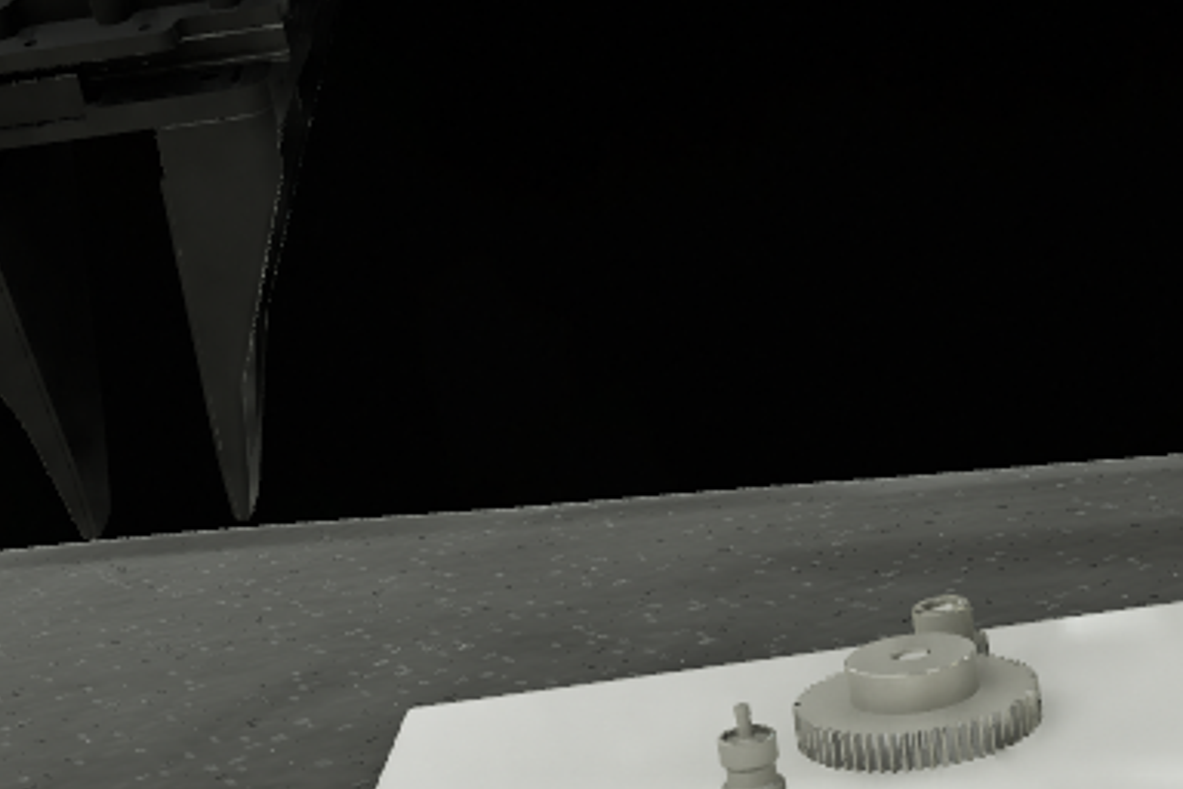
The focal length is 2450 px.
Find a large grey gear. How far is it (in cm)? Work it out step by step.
Location: (839, 710)
Endpoints: (795, 717), (1037, 687)
Size in pixels = sqrt((1037 - 795)^2 + (717 - 687)^2) = 244 px
Actual size: about 6.1 cm
Depth = focal length * actual size / size in pixels = 2450 * 6.1 / 244 = 61.2 cm
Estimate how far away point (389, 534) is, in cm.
93.6
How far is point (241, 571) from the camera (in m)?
0.91
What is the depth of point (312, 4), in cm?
49.0
